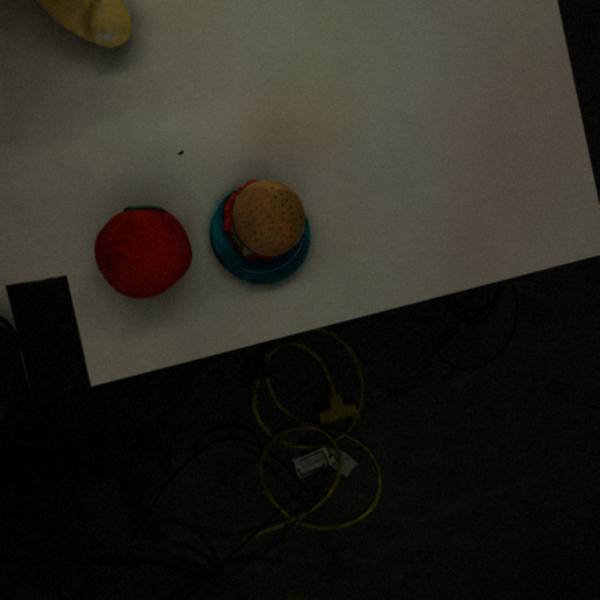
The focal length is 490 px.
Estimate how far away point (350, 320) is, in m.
1.33
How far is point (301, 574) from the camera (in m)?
1.30
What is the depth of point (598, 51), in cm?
152.6
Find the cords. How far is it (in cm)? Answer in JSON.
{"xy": [191, 573], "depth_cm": 64.5}
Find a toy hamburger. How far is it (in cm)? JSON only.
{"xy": [262, 232], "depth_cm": 43.2}
